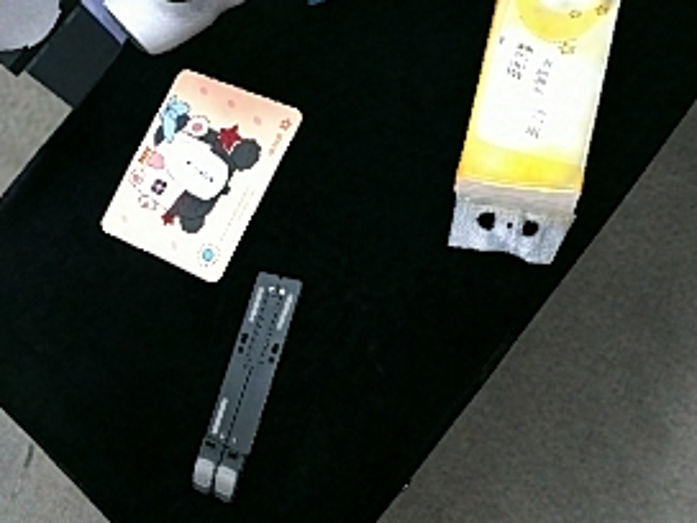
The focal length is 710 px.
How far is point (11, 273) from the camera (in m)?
1.047
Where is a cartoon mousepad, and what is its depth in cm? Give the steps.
Position in the image: (213, 103)
Opposite edges: (158, 256), (242, 89)
Apparent span = sqrt((242 - 158)^2 + (256 - 89)^2) = 187 px
Real span: about 25.8 cm
Depth = focal length * real span / apparent span = 710 * 25.8 / 187 = 98.0 cm
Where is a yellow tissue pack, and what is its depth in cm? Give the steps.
Position in the image: (549, 24)
Opposite edges: (474, 101), (594, 126)
Apparent span = sqrt((594 - 474)^2 + (126 - 101)^2) = 123 px
Real span: about 12.9 cm
Depth = focal length * real span / apparent span = 710 * 12.9 / 123 = 74.5 cm
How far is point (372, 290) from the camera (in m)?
0.877
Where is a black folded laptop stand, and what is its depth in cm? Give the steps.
Position in the image: (275, 308)
Opposite edges: (212, 491), (283, 277)
Apparent span = sqrt((283 - 212)^2 + (491 - 277)^2) = 225 px
Real span: about 27.9 cm
Depth = focal length * real span / apparent span = 710 * 27.9 / 225 = 88.0 cm
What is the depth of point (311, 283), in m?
0.903
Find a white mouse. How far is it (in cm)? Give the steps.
Position in the image: (193, 160)
Opposite edges: (164, 154), (225, 184)
Apparent span = sqrt((225 - 164)^2 + (184 - 154)^2) = 68 px
Real span: about 9.7 cm
Depth = focal length * real span / apparent span = 710 * 9.7 / 68 = 101.3 cm
